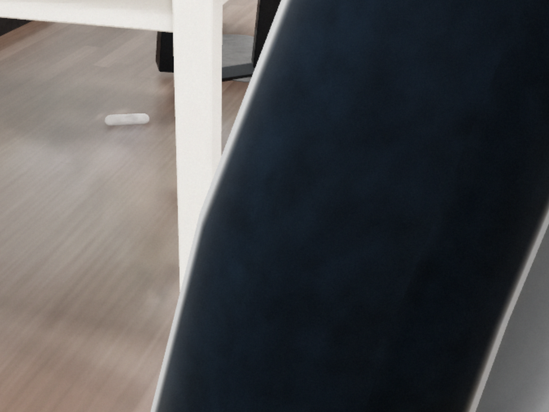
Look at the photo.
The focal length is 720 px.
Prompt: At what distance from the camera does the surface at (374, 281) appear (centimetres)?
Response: 5.0 centimetres

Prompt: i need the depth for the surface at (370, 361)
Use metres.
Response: 0.051 metres

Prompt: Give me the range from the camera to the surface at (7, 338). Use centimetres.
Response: 136.5 centimetres

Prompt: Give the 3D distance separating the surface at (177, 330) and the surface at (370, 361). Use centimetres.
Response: 1.8 centimetres

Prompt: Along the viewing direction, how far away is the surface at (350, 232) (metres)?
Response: 0.051 metres

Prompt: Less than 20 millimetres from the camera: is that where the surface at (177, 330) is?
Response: no

